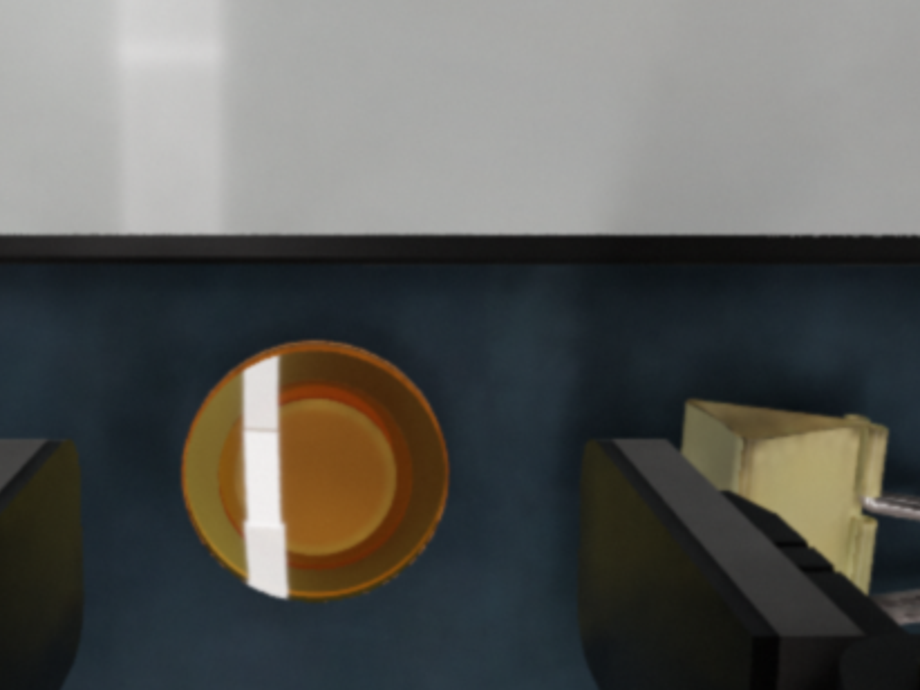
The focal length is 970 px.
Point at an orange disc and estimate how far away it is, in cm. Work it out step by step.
Location: (301, 429)
Edge pixels: (181, 471), (447, 471)
Size in pixels = 447 - 181 = 266 px
Physical size: about 3.0 cm
Depth = focal length * physical size / size in pixels = 970 * 3.0 / 266 = 10.9 cm
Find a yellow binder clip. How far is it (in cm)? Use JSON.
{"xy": [789, 449], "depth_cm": 10.2}
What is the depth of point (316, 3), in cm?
10.4
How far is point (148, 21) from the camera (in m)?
0.105
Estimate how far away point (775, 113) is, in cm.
10.6
